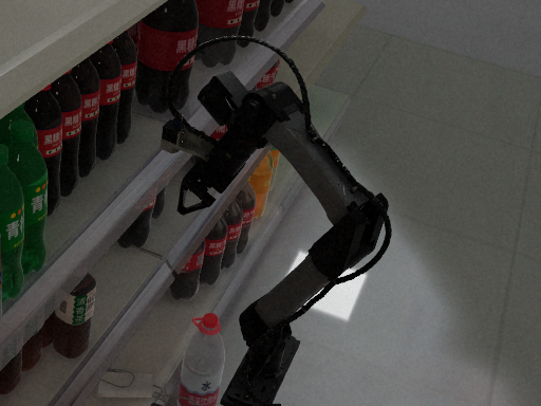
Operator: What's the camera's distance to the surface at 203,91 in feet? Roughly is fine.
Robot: ~4 ft
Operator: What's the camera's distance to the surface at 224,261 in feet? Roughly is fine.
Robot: ~8 ft
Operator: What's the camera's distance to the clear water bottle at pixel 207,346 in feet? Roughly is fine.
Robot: ~6 ft
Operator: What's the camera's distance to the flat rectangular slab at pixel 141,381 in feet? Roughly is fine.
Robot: ~6 ft
